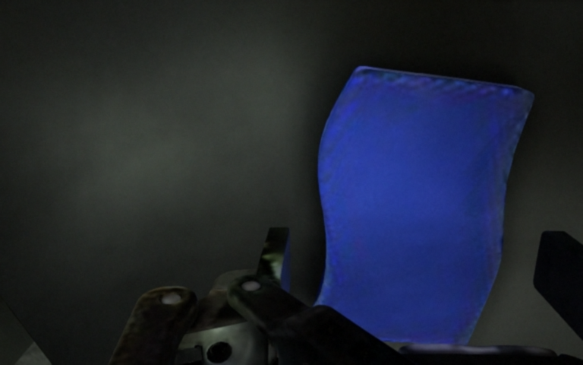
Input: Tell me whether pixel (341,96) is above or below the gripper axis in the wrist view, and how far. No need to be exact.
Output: 5 cm up relative to the gripper axis.
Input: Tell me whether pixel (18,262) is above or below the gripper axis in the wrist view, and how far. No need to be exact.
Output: 3 cm down relative to the gripper axis.
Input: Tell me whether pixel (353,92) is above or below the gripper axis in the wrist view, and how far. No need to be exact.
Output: 5 cm up relative to the gripper axis.
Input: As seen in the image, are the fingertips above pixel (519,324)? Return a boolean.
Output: True.
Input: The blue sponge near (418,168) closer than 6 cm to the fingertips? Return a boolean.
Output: true
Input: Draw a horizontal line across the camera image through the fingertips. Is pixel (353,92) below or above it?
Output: Pixel (353,92) appears above the fingertips in the camera image.
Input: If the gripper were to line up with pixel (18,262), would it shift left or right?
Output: Left!
